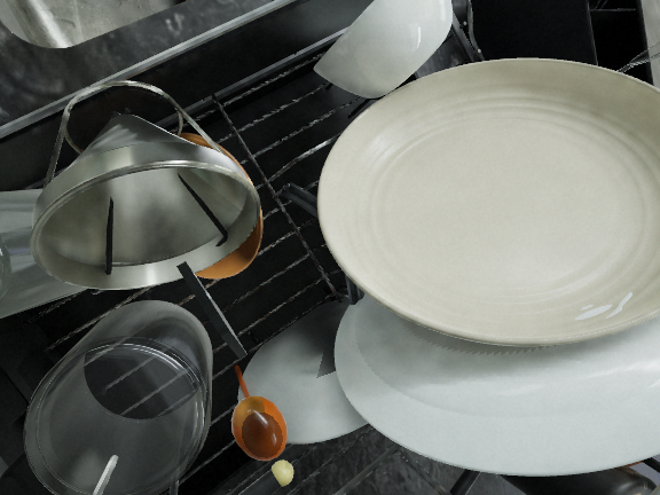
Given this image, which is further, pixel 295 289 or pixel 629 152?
pixel 295 289

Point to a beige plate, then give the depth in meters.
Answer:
[598,186], 0.265 meters

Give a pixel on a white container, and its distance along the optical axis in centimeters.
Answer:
(372, 57), 29.2 centimeters

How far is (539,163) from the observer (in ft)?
0.938

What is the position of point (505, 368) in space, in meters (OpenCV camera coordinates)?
(0.084, 0.058, 0.206)

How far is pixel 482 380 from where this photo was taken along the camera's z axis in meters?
0.206

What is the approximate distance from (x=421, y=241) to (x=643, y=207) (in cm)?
12.8

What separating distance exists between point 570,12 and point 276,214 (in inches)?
12.10

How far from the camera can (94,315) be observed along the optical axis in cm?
36.9

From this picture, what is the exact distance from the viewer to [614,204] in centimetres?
25.4

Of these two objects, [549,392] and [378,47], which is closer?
[549,392]

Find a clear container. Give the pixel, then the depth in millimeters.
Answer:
[123,440], 205 millimeters

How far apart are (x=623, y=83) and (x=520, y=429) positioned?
0.232 m

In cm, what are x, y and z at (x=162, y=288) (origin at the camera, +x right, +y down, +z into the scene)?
(-14.9, 3.6, 38.5)

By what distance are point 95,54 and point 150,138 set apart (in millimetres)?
262

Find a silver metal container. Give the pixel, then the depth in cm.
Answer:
(147, 204), 25.6 cm

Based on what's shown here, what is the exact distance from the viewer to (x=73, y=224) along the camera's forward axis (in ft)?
0.730

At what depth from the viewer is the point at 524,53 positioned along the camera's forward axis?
414mm

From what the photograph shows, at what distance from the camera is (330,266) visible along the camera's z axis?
1.411ft

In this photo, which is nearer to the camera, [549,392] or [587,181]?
[549,392]

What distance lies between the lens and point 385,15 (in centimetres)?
27.4
